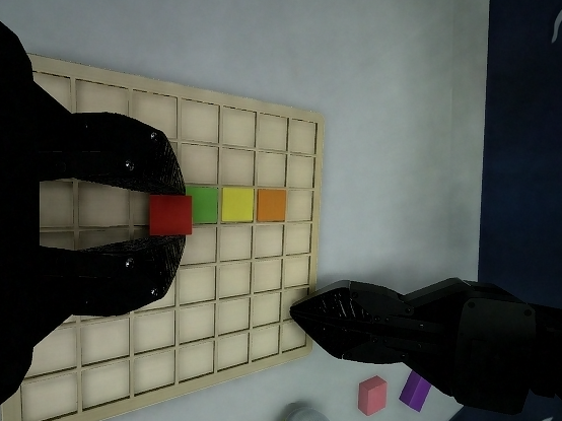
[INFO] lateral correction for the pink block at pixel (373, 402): right
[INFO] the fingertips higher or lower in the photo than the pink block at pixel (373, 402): higher
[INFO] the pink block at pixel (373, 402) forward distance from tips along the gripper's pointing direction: 153mm
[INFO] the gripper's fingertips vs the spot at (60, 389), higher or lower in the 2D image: higher
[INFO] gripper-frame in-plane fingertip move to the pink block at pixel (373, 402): right: 146mm / down: 201mm
